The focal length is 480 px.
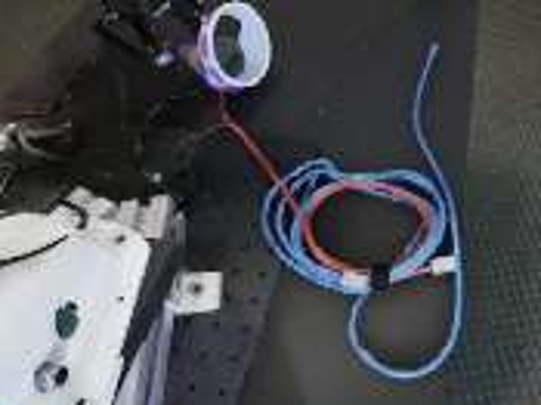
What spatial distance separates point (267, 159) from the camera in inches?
20.85

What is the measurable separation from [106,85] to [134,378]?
1.423ft

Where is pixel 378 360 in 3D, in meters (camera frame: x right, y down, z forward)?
(0.097, 0.128, 0.384)

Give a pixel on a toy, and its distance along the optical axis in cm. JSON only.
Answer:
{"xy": [221, 57], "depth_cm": 61.1}

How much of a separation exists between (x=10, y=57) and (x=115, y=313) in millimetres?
2028

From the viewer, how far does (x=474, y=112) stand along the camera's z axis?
1363 millimetres

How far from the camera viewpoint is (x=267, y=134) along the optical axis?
569mm

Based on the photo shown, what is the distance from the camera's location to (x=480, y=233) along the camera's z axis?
1132mm

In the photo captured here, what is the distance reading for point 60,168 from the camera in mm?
602

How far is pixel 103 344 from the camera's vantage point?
378 mm

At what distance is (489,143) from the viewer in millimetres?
1281

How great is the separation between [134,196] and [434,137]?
32.1cm

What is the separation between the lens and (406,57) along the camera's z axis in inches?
23.10

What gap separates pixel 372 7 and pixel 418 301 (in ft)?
1.478

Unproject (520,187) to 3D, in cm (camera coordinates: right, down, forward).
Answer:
(69.8, -4.4, 117.1)
